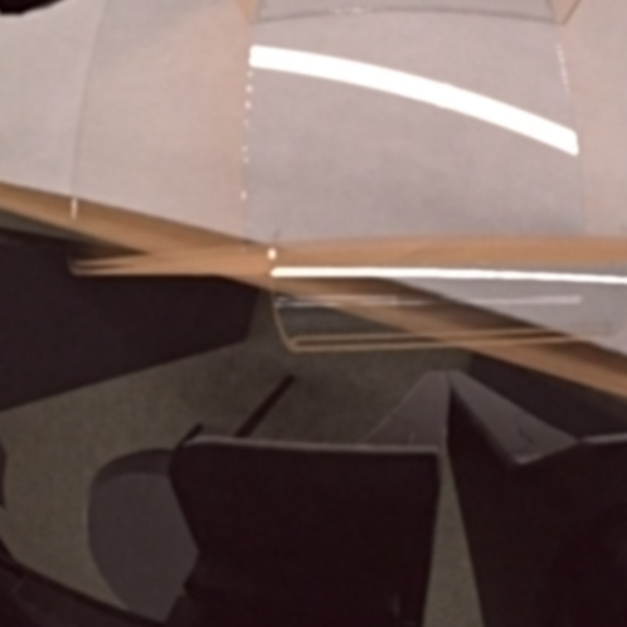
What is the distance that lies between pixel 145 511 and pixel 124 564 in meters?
0.118

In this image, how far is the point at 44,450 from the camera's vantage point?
1.054 metres

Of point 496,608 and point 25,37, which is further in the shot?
point 25,37

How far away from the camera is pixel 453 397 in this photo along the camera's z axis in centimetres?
8.6

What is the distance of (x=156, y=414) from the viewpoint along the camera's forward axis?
956mm

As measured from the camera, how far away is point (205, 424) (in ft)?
3.048

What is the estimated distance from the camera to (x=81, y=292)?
14.03 inches

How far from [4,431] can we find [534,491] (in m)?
1.576

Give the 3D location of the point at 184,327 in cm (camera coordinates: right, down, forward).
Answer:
(-19.6, 2.1, 59.7)

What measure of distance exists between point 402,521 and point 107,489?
53.9cm

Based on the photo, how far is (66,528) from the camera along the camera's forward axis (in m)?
1.059

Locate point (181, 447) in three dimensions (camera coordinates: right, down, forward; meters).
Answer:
(-0.014, 0.014, 0.039)

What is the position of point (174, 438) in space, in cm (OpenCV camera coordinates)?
(-35.4, 30.5, 94.9)

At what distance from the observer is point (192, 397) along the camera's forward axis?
93.3 centimetres

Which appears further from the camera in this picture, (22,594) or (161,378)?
(161,378)

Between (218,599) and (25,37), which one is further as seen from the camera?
(25,37)

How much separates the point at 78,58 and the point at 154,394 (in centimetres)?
87.7

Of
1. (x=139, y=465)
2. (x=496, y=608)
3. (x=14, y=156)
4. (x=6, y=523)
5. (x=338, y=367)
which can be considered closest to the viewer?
(x=496, y=608)

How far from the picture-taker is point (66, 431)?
1027 millimetres

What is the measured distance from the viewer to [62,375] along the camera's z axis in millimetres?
354

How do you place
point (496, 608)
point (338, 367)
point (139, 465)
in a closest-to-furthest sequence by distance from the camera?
1. point (496, 608)
2. point (139, 465)
3. point (338, 367)

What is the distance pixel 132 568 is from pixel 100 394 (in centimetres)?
64.1
